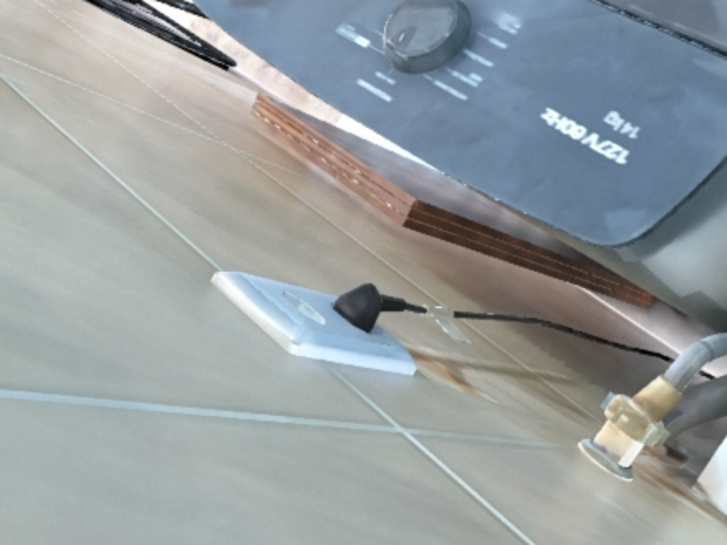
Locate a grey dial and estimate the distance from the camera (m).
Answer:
(431, 38), 0.822 m

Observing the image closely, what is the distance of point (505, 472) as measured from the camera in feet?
1.789

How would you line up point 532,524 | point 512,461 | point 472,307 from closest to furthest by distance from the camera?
point 532,524 → point 512,461 → point 472,307

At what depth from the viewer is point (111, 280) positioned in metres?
0.497

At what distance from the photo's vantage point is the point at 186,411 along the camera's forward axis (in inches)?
15.67

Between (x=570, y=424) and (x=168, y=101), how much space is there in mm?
667

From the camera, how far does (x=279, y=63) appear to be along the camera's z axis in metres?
0.912

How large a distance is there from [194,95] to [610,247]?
2.747ft

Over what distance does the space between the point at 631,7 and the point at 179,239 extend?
1.285ft

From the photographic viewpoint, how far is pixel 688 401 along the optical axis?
77.0 centimetres

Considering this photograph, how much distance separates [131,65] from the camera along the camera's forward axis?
1313 mm

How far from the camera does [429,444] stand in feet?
1.709

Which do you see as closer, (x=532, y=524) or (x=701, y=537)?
(x=532, y=524)

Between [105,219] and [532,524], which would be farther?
[105,219]

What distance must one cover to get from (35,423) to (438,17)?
1.933ft

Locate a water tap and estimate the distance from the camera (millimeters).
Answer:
[633,421], 661 millimeters

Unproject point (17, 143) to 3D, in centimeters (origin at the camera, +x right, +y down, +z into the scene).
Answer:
(-22.0, -8.2, 64.5)

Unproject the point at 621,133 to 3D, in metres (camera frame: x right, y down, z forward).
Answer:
(0.189, -0.102, 0.718)

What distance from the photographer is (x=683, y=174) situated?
0.680m

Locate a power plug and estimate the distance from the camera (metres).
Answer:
(363, 307), 0.617 metres
